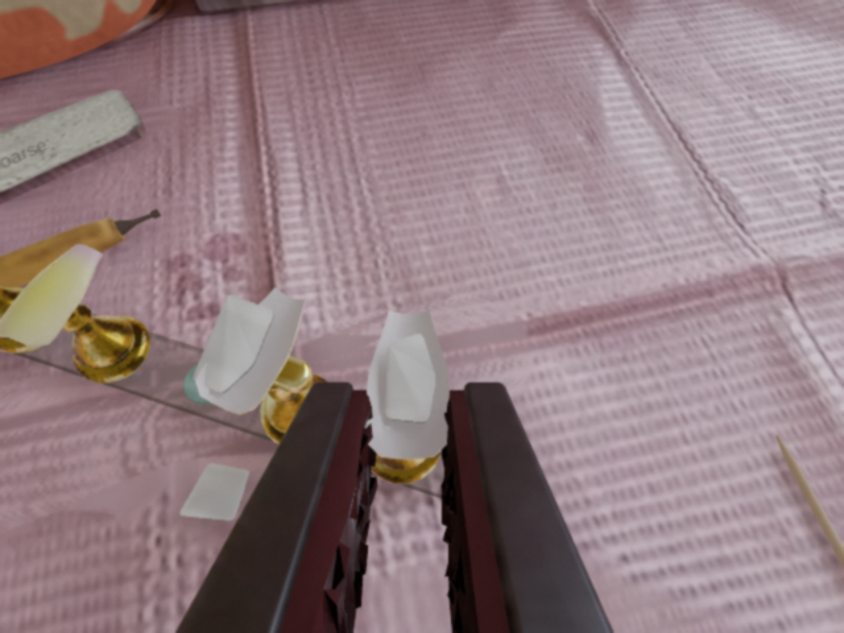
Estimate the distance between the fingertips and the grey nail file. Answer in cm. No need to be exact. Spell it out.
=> Thirteen centimetres.
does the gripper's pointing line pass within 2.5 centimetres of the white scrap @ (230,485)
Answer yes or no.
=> No.
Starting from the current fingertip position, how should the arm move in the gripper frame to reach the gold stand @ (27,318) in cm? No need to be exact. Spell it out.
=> Left: six centimetres, up: one centimetre, forward: two centimetres.
